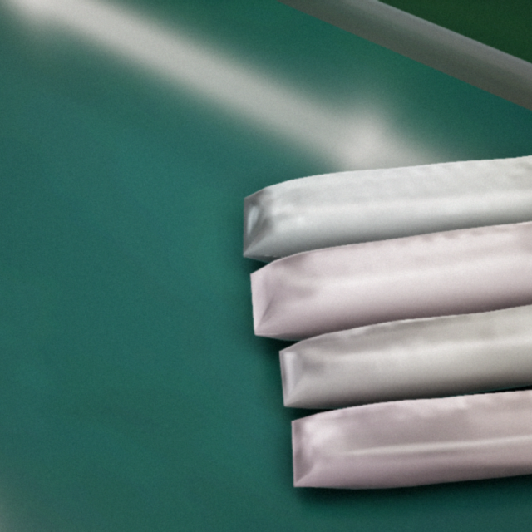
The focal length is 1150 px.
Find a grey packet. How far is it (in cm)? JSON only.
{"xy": [520, 361], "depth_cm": 25.2}
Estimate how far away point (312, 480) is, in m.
0.244
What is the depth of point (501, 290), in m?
0.264
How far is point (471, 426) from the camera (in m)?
0.243
